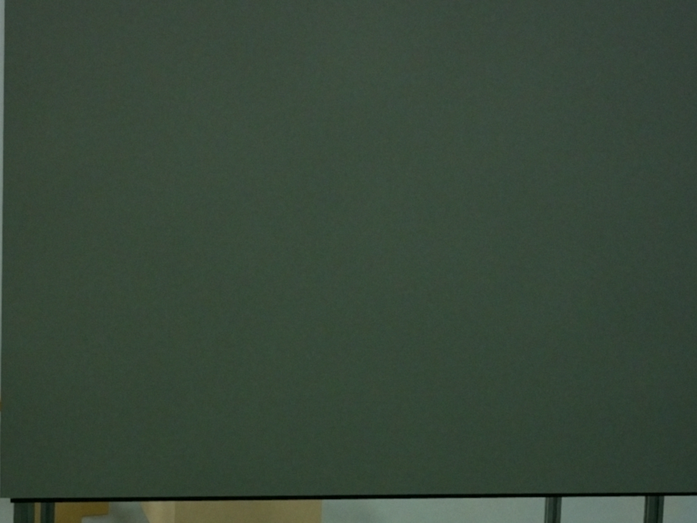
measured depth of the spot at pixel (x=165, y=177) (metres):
3.0
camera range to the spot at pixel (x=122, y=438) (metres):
3.1
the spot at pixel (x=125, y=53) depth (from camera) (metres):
3.0
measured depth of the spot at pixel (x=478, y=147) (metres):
3.1
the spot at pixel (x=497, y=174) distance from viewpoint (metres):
3.1
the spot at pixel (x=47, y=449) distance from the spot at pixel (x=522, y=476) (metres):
0.7
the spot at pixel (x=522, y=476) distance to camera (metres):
3.2
